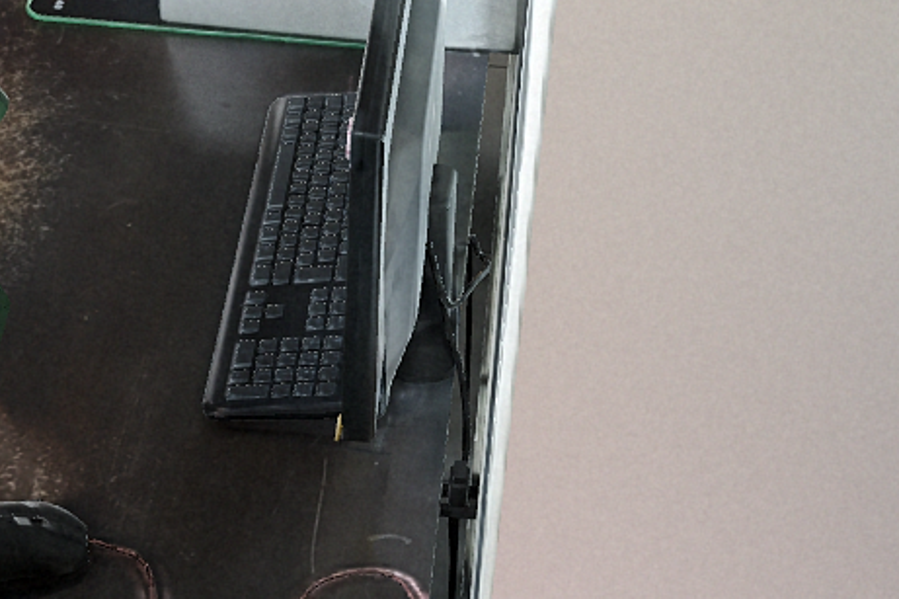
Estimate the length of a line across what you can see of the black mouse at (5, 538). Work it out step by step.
Physical span ≈ 6.2 cm
Endpoints: (0, 501), (11, 579)
Span in the image = √((11 - 0)² + (579 - 501)²) = 79 px
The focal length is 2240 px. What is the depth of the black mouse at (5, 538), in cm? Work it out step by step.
Distance = focal length × physical span / span in the image = 2240 × 6.2 / 79 = 175.8 cm
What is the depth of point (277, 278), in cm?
199.7
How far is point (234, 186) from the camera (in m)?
2.13
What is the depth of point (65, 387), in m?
1.91
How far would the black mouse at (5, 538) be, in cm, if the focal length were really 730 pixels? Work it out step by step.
Distance = focal length × physical span / span in the image = 730 × 6.2 / 79 = 57.3 cm
